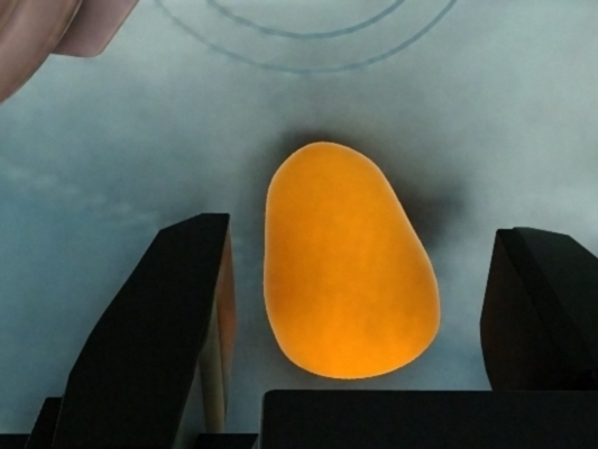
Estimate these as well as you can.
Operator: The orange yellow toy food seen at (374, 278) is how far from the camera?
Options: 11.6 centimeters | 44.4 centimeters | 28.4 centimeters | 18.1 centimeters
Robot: 11.6 centimeters
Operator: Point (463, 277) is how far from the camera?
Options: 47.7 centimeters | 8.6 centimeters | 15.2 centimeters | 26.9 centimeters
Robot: 15.2 centimeters
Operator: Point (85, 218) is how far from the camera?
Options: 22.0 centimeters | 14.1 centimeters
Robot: 14.1 centimeters
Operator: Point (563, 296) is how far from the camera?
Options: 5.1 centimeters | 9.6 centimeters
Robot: 9.6 centimeters
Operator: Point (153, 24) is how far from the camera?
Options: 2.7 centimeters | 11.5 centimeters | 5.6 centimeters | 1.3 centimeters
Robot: 11.5 centimeters
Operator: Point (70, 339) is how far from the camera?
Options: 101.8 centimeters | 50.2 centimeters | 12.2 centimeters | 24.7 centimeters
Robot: 12.2 centimeters
